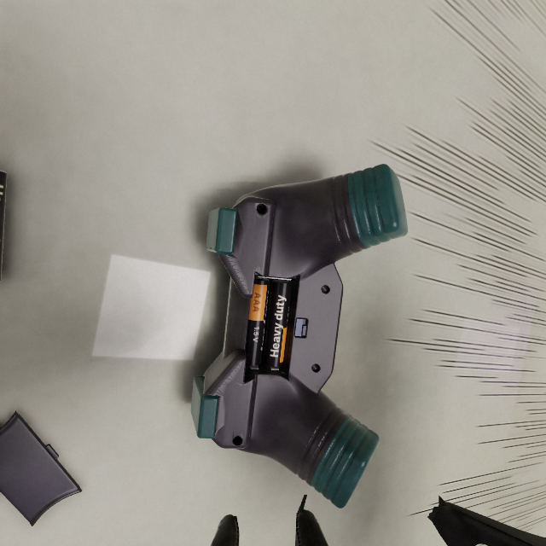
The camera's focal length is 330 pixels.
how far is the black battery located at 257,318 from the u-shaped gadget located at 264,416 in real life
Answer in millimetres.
48 mm
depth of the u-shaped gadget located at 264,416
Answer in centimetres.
16.0 cm
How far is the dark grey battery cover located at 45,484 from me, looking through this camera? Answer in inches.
5.8 in
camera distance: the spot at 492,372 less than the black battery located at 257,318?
nope
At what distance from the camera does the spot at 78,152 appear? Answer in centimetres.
14.3 cm
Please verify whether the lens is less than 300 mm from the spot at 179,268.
yep
